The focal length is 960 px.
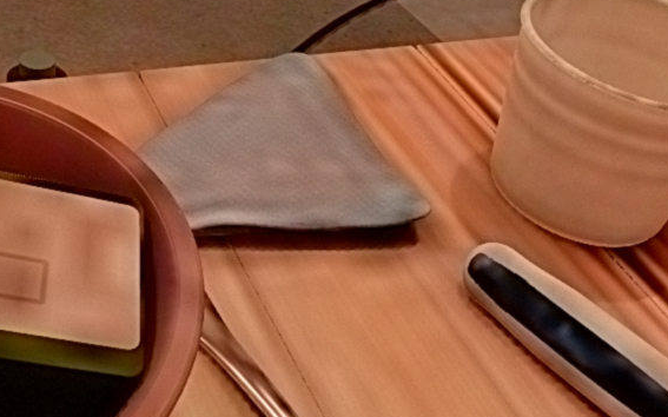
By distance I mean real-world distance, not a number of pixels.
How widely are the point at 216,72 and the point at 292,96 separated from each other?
4.3cm

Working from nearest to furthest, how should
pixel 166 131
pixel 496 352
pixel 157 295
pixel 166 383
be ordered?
1. pixel 166 383
2. pixel 157 295
3. pixel 496 352
4. pixel 166 131

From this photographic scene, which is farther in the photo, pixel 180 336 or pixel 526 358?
pixel 526 358

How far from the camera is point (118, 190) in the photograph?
0.819ft

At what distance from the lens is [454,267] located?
36.9 centimetres

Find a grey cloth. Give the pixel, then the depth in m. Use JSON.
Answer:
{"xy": [245, 136], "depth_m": 0.394}

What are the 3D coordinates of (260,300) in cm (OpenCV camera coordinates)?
(-2.6, 3.2, 33.6)

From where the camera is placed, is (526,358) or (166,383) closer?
(166,383)

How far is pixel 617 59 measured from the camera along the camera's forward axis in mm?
430

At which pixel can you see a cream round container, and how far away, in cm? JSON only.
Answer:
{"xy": [607, 174], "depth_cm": 36.8}

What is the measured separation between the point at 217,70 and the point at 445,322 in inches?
6.70

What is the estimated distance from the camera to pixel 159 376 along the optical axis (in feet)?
0.655

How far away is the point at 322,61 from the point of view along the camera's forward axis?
467mm

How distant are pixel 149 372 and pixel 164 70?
254 millimetres

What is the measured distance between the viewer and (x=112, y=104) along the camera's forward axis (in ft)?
1.332

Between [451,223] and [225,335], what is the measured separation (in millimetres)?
118

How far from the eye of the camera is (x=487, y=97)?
1.545 ft

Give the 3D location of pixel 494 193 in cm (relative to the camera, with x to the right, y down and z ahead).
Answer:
(6.7, -0.6, 41.1)

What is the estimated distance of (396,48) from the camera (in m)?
0.490
